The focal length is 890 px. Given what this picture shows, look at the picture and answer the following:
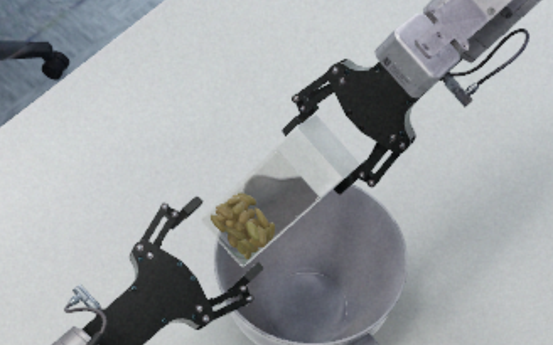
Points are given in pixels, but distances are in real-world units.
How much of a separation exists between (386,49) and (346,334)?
1.722ft

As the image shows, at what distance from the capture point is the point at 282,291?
1058mm

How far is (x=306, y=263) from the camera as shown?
107.2 centimetres

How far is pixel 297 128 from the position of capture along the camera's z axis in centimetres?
71.7

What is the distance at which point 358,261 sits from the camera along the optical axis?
1.044 m

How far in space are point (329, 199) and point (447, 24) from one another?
1.489 feet

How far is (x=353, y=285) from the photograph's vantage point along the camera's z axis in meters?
1.050

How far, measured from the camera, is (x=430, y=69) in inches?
21.86

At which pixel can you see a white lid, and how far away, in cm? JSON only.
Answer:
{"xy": [329, 153], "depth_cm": 72.9}

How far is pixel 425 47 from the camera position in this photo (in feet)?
1.837

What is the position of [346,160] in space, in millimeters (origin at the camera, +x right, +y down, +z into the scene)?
(59, -9, 746)

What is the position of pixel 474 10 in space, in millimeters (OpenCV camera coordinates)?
(136, -110, 611)

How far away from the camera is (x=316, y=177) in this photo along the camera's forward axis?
0.721m
